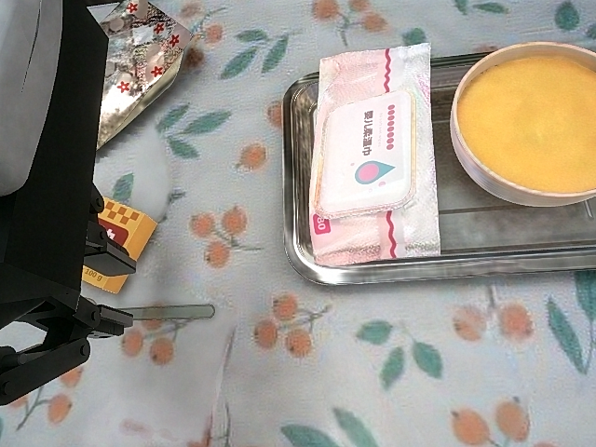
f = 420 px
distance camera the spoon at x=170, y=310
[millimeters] 307
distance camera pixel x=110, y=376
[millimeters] 300
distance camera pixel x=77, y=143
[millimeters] 117
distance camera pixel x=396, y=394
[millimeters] 271
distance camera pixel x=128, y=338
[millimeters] 308
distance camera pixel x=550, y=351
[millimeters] 268
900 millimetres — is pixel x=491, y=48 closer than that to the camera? yes
